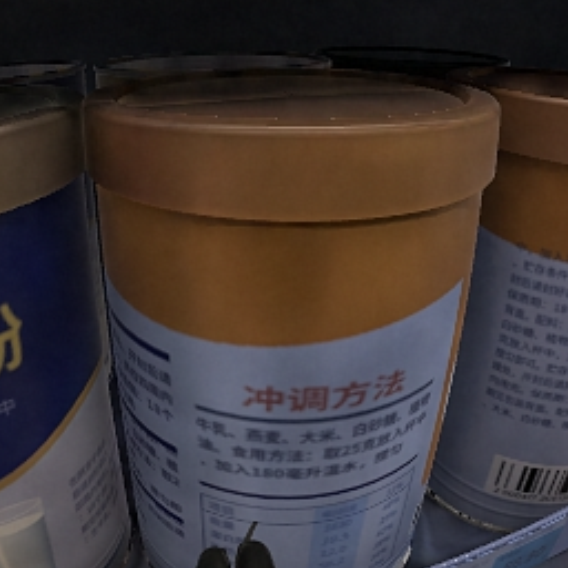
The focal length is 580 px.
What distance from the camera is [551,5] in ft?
1.641

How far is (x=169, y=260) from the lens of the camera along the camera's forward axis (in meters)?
0.143

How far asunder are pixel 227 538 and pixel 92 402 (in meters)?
0.064

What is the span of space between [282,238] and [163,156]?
0.108 ft

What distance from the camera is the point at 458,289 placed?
0.165m

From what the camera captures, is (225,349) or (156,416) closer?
(225,349)

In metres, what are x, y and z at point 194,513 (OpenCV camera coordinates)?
(-0.028, 0.077, 0.183)

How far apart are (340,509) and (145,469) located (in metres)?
0.067

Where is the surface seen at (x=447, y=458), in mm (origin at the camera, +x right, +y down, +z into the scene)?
(76, 82, 259)

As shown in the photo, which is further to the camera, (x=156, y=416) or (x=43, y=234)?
(x=156, y=416)

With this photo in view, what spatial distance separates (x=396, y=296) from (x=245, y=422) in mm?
53

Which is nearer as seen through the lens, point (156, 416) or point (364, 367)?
point (364, 367)

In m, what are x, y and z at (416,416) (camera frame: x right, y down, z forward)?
(0.040, 0.041, 0.173)

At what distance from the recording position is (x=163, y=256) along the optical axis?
0.143 meters

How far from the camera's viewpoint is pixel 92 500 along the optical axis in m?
0.195

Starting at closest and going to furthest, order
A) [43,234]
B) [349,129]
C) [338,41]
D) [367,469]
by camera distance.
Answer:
[349,129] → [43,234] → [367,469] → [338,41]

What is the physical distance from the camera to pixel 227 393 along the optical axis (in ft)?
0.506

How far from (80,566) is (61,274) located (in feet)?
0.389

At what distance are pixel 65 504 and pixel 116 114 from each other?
0.431 feet

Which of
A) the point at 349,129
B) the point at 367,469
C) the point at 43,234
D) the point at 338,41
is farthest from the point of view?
the point at 338,41

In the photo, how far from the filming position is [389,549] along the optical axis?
0.206 meters

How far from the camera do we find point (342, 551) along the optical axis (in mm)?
188

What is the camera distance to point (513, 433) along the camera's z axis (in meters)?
0.227
